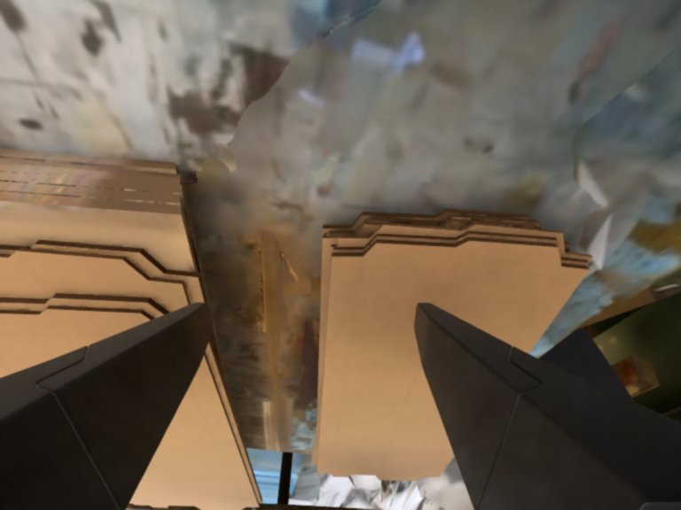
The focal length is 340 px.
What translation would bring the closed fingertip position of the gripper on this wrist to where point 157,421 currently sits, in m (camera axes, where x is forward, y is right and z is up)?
(-0.028, -0.035, -0.022)

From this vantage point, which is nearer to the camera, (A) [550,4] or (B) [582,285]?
(A) [550,4]

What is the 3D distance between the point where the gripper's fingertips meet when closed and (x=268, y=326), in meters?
0.126

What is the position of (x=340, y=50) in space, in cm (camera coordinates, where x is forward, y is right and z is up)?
(12.5, 0.0, 7.4)

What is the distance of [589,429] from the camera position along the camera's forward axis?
1.82 inches

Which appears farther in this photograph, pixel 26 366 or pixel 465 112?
pixel 26 366

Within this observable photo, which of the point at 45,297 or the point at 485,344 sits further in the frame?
the point at 45,297

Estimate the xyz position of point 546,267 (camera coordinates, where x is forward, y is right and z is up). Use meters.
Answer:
(0.160, 0.095, -0.006)

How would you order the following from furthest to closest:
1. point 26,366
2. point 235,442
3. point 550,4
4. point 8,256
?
point 235,442 → point 26,366 → point 8,256 → point 550,4

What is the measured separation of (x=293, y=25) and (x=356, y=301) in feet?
0.391

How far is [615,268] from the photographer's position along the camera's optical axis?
193mm

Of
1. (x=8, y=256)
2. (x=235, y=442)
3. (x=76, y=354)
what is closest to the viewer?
(x=76, y=354)

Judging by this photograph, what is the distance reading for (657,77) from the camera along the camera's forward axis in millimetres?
130

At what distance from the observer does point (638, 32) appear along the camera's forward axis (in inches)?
4.76

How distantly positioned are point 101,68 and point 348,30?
0.303 ft

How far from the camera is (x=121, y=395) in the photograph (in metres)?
0.071

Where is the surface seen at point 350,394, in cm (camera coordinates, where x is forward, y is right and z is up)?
(23.4, 0.7, -9.5)

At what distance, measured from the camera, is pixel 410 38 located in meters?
0.122

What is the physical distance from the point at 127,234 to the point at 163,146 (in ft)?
0.134

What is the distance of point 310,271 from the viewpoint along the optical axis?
0.195 meters

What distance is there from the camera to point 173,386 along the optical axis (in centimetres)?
8.9

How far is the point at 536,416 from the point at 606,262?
18.3 cm

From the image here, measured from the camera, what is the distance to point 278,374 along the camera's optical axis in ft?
0.869

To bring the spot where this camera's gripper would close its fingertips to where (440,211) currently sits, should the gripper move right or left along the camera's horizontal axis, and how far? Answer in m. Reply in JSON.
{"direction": "right", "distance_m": 0.057}

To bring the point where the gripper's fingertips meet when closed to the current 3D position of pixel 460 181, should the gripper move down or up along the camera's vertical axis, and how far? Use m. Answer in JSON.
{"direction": "up", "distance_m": 0.052}

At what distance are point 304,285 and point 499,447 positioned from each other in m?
0.149
